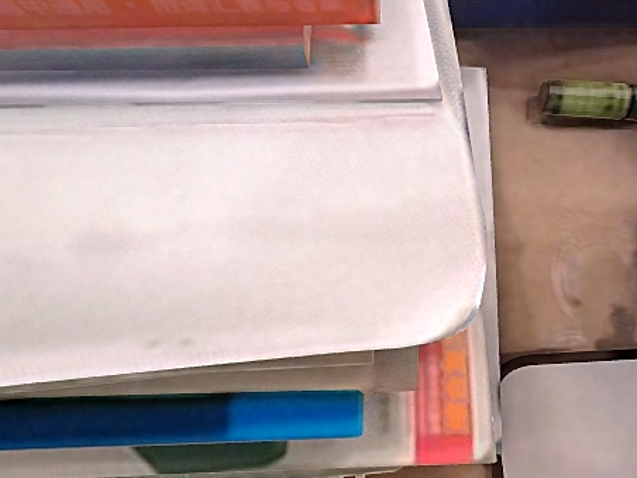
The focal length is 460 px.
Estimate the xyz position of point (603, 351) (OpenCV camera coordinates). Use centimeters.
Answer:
(14.6, 5.7, 20.4)

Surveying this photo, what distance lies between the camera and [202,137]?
0.461ft

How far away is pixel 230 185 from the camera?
0.440 ft

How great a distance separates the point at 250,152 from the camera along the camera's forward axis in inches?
5.37

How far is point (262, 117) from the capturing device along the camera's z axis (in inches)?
5.51

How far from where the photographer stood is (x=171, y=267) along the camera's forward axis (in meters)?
0.131

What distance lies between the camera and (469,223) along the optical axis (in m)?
0.117

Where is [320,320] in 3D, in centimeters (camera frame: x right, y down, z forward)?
(0.4, 2.1, 12.1)

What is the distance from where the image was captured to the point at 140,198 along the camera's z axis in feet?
0.451

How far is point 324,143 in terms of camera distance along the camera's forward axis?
0.438 ft

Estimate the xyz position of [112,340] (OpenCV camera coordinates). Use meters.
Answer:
(-0.048, 0.026, 0.131)

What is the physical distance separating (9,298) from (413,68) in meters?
0.121

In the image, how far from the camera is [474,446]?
0.540 feet
